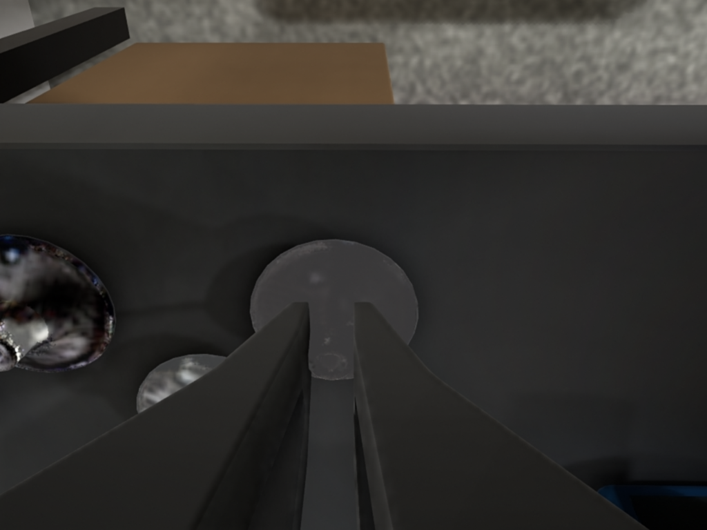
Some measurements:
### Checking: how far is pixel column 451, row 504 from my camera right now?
The distance from the camera to pixel column 451, row 504 is 3.7 centimeters.

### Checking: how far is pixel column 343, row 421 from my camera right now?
The camera is separated from pixel column 343, row 421 by 13.0 centimeters.

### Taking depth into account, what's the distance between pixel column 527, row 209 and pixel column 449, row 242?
The distance of pixel column 527, row 209 from pixel column 449, row 242 is about 1.5 centimeters.

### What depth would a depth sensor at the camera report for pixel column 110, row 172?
The distance between the camera and pixel column 110, row 172 comes out to 10.0 centimeters.

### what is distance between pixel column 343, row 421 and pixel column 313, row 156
A straight line from pixel column 343, row 421 to pixel column 313, row 156 would be 6.2 centimeters long.

